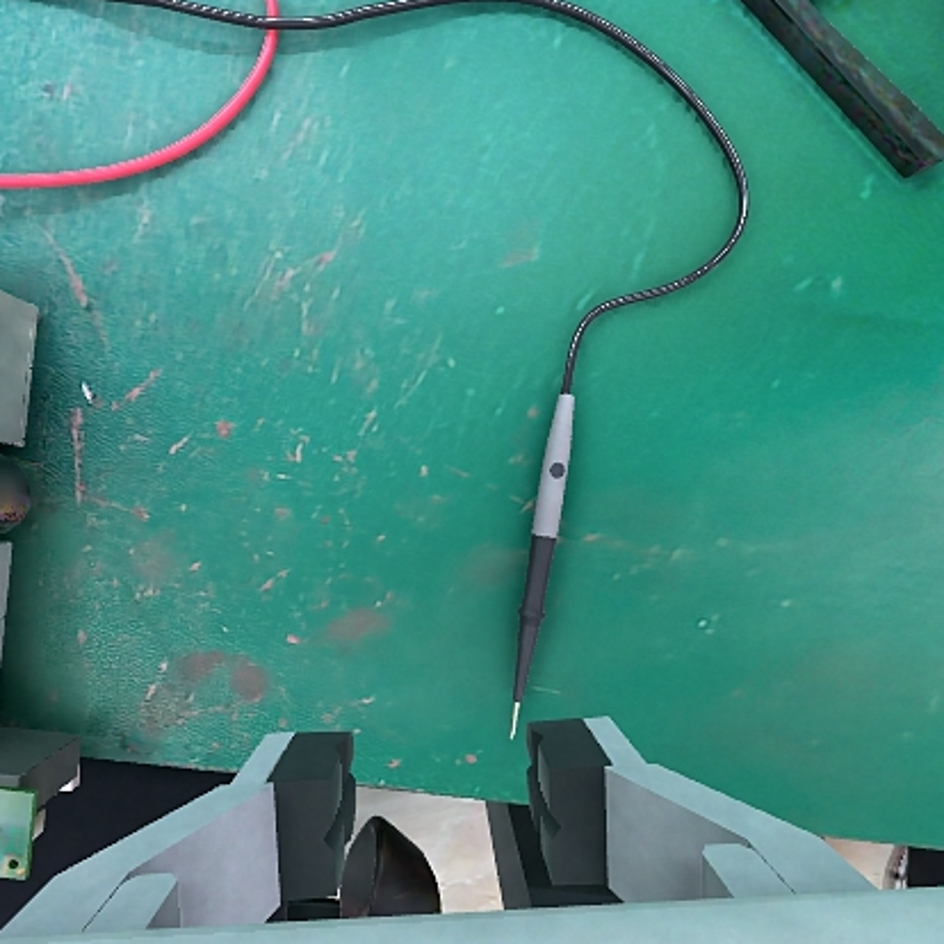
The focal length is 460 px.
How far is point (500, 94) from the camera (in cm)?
17.6
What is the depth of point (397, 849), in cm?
34.4
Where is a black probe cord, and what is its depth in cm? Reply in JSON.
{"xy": [705, 112], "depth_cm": 17.4}
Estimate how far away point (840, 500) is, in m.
0.186
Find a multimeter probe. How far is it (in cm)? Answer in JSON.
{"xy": [546, 511], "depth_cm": 17.4}
